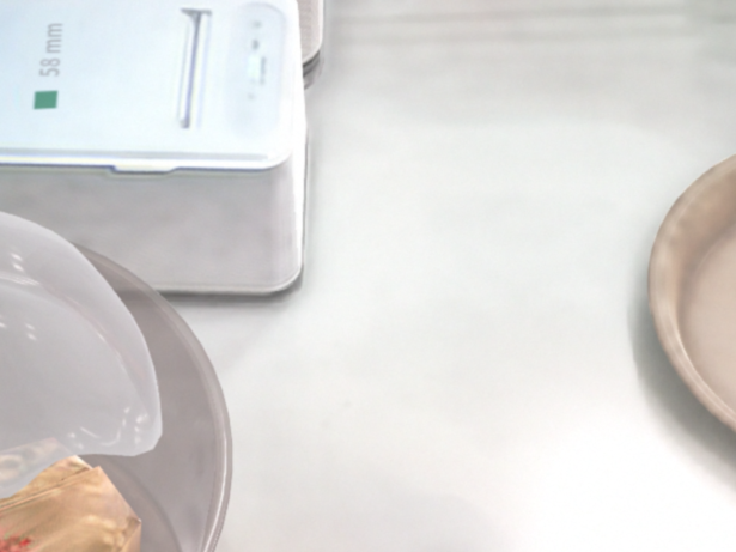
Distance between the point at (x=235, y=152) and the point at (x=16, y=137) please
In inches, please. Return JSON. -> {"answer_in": 3.6}
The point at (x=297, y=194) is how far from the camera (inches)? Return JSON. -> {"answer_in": 35.2}
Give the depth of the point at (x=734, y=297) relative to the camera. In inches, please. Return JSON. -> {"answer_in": 36.4}
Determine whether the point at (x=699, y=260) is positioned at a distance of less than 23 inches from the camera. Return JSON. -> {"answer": false}
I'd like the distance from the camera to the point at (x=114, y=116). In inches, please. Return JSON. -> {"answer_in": 34.0}
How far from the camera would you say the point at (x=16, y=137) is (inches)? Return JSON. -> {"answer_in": 33.7}
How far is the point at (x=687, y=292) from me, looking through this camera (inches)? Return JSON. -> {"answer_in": 36.4}
